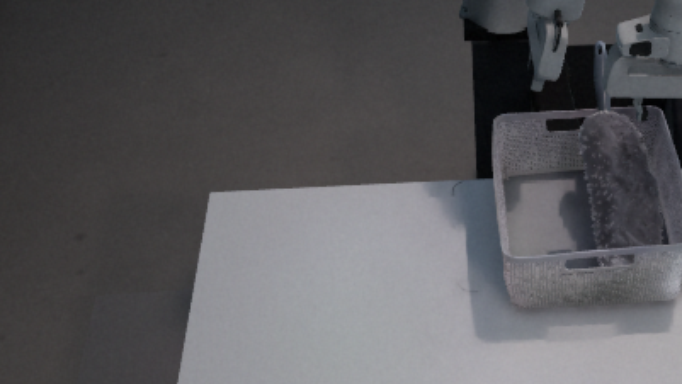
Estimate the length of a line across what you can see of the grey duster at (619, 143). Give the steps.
True size: about 10.5 cm
Endpoints: (580, 150), (644, 140)
Apparent size = sqrt((644 - 580)^2 + (150 - 140)^2) = 65 px
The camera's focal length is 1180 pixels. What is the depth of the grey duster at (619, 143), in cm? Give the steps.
Distance = focal length * true size / apparent size = 1180 * 10.5 / 65 = 190.6 cm
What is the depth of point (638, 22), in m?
1.693
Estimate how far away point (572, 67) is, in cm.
276.7
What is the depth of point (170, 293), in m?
2.898
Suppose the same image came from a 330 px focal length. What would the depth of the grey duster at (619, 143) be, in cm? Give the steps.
Distance = focal length * true size / apparent size = 330 * 10.5 / 65 = 53.3 cm
